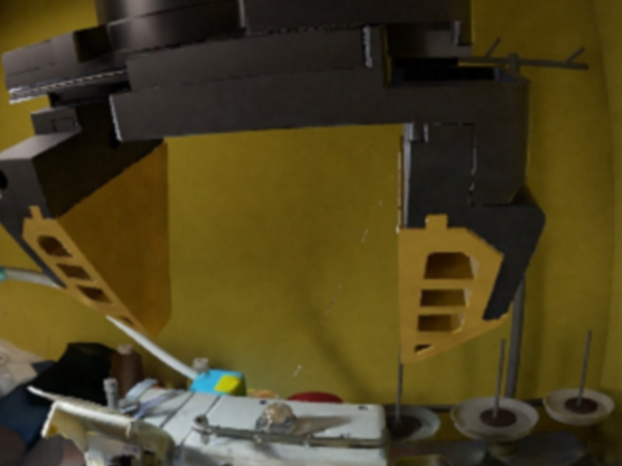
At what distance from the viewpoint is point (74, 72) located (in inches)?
2.95

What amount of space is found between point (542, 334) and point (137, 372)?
56.4 centimetres

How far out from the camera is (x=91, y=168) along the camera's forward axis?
0.106 metres

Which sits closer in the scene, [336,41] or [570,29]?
[336,41]

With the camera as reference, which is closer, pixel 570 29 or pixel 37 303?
pixel 570 29

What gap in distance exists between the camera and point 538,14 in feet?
1.747

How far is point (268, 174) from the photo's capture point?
0.596m

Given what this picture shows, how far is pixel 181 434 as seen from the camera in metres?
0.245

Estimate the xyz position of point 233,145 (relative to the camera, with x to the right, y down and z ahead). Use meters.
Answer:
(-0.108, -0.122, 0.601)

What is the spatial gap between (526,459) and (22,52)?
0.650 meters

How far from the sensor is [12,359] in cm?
58.7

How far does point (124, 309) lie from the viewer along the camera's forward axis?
4.88 inches

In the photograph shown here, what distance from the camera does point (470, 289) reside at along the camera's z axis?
88 millimetres

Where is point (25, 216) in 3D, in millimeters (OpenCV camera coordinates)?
(-72, -3, 95)

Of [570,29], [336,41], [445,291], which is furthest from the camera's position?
[570,29]

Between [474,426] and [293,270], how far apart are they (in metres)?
0.311

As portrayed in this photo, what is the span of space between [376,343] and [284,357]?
131 millimetres

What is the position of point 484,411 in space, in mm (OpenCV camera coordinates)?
(212, 221, 484)

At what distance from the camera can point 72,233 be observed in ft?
0.323

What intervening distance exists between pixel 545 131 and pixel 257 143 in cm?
40.8

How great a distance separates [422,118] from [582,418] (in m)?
0.519

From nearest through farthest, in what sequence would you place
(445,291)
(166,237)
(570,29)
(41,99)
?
(445,291) → (166,237) → (570,29) → (41,99)

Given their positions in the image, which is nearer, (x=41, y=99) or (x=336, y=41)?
(x=336, y=41)
